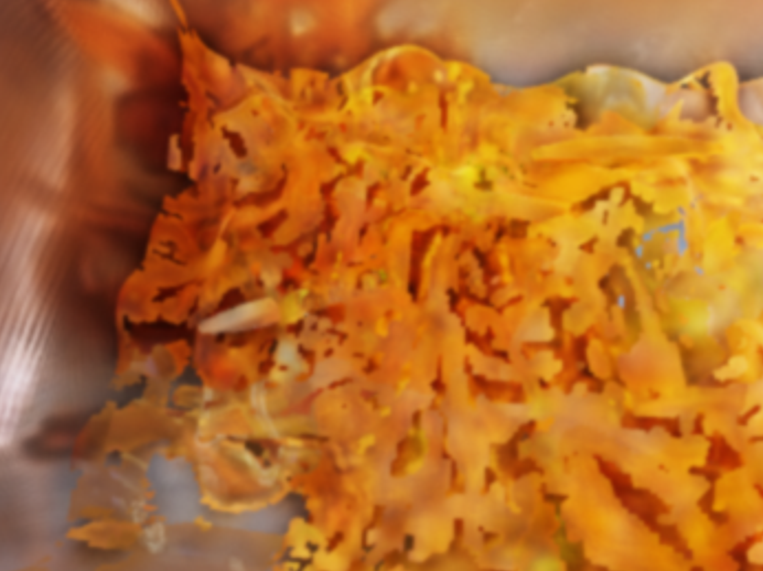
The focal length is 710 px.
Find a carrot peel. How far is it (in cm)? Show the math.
Location: (530, 212)
Opposite edges: (465, 200), (565, 213)
Apparent span = √((565 − 465)² + (213 − 200)²) = 101 px
Real span ≈ 3.8 cm
Distance from the camera = focal length × real span ÷ apparent span = 710 × 3.8 ÷ 101 = 26.7 cm
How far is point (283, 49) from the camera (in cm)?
31.3
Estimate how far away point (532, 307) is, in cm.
25.0
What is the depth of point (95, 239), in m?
0.272
